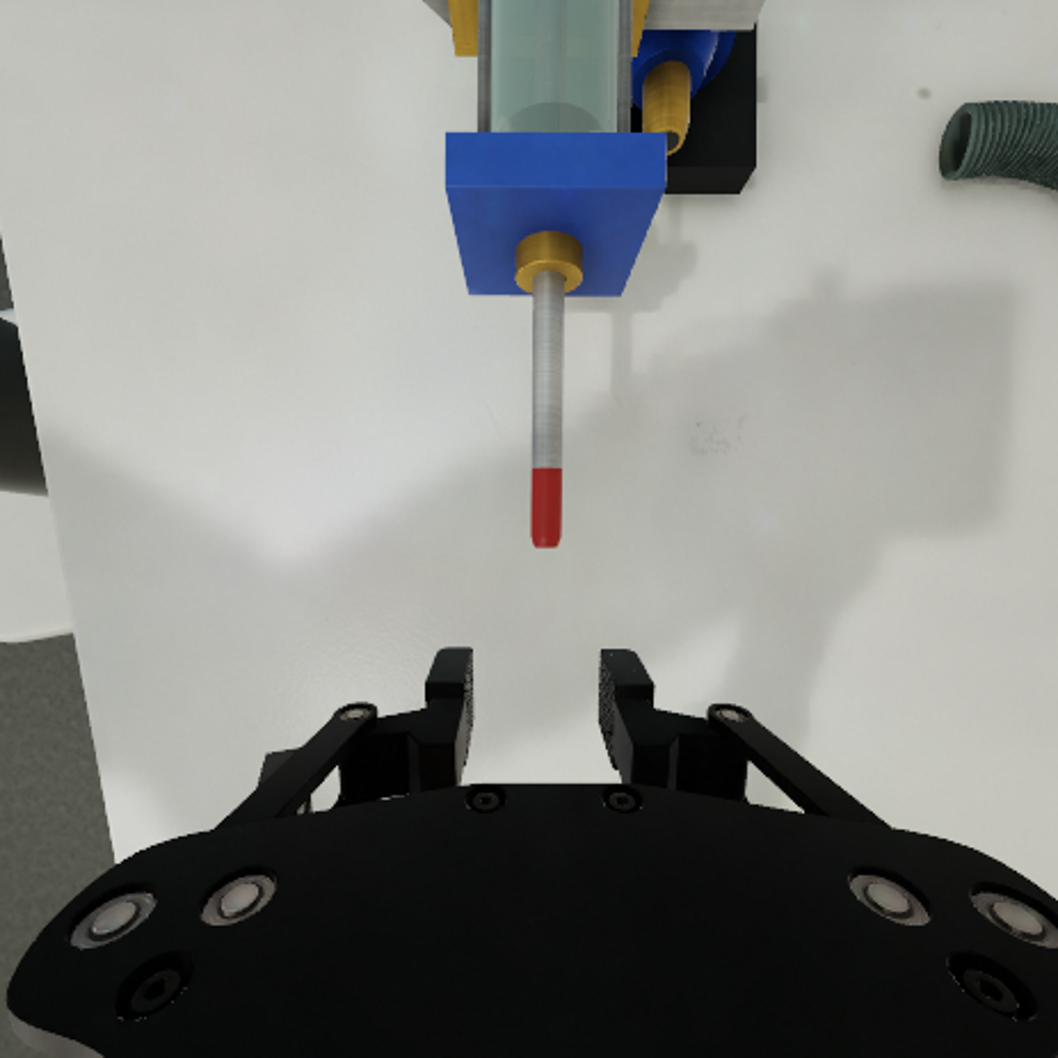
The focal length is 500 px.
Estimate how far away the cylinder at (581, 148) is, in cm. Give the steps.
Actual size ≈ 4.6 cm
Edge pixels: (445, 148), (667, 148)
Size in pixels = 667 - 445 = 222 px
Distance from the camera = focal length · actual size / size in pixels = 500 · 4.6 / 222 = 10.4 cm
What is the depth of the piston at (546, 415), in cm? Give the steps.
Actual size ≈ 6.9 cm
Edge pixels: (545, 547), (549, 269)
Size in pixels = √((549 - 545)² + (547 - 269)²) = 278 px
Distance from the camera = focal length · actual size / size in pixels = 500 · 6.9 / 278 = 12.4 cm
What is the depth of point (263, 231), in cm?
22.5
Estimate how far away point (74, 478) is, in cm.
22.6
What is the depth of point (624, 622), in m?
0.22
